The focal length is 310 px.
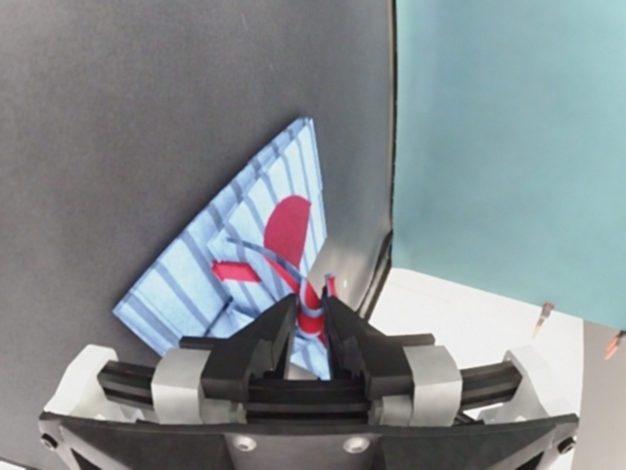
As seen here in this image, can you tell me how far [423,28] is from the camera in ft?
1.48

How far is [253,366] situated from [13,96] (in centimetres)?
13.6

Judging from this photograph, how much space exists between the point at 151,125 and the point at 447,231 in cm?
77.2

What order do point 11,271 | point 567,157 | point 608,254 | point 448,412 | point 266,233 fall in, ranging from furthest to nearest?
1. point 608,254
2. point 567,157
3. point 266,233
4. point 11,271
5. point 448,412

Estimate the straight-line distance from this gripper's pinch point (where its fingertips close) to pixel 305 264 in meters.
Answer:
0.17

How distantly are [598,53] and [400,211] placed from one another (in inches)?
23.45

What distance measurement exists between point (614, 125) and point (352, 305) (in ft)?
2.21

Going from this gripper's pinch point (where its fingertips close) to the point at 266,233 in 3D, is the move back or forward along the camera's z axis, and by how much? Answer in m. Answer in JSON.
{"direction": "forward", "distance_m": 0.070}

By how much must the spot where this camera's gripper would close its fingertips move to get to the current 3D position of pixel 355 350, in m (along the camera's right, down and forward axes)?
(0.014, -0.003, -0.076)

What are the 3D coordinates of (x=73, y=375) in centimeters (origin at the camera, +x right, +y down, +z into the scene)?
(-7.2, 4.2, 6.7)

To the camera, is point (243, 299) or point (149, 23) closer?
point (149, 23)

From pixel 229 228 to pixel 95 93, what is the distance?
0.370 feet

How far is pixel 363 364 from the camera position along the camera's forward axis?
2.89 inches

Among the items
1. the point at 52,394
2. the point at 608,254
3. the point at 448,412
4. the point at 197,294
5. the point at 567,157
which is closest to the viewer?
the point at 448,412

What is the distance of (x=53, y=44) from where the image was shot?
79 mm

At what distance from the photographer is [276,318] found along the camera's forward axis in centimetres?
12.3

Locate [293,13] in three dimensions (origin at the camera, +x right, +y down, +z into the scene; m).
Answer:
(-0.016, -0.189, 0.218)

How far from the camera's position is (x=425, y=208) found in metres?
0.75

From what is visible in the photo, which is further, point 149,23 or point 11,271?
point 149,23

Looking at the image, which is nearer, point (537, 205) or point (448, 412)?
point (448, 412)

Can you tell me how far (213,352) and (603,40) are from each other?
2.202 ft

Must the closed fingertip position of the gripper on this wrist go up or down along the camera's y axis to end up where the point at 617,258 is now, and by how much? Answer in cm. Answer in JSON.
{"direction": "down", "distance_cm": 2.7}

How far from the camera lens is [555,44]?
1.144 feet

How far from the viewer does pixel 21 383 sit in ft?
0.30

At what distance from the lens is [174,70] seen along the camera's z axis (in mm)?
143

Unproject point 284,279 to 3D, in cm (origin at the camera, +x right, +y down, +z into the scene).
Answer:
(-1.5, 2.4, 16.5)

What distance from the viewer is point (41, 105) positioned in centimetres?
8.5
